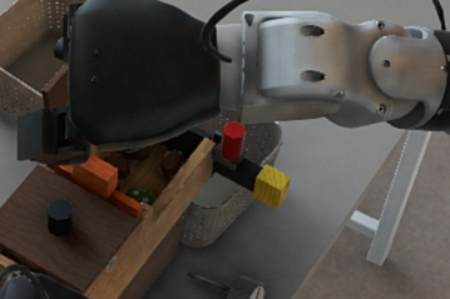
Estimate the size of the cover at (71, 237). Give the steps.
Real span ≈ 8.1 cm
Opposite edges: (6, 201), (111, 260)
Apparent span = sqrt((111 - 6)^2 + (260 - 201)^2) = 120 px
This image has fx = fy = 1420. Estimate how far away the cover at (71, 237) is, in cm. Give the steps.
Depth = focal length * real span / apparent span = 1420 * 8.1 / 120 = 95.8 cm
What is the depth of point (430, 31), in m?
0.81
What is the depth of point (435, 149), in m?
2.06
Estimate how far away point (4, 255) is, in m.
0.91
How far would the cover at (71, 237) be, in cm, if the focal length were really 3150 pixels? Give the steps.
Depth = focal length * real span / apparent span = 3150 * 8.1 / 120 = 212.6 cm
